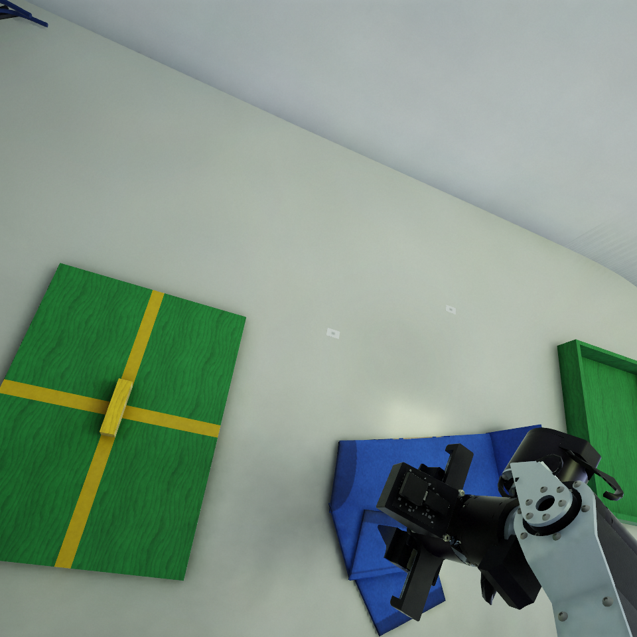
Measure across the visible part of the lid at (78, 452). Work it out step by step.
True size: about 29.7 cm
Opposite edges: (52, 566), (120, 280)
Apparent size = sqrt((120 - 52)^2 + (566 - 280)^2) = 294 px
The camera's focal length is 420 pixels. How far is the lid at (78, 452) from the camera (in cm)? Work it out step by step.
Distance from the camera = focal length * true size / apparent size = 420 * 29.7 / 294 = 42.4 cm
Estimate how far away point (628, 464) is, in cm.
73.3
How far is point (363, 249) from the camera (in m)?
0.694
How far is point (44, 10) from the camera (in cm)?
63.2
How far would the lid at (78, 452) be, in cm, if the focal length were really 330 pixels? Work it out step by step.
Distance from the camera = focal length * true size / apparent size = 330 * 29.7 / 294 = 33.3 cm
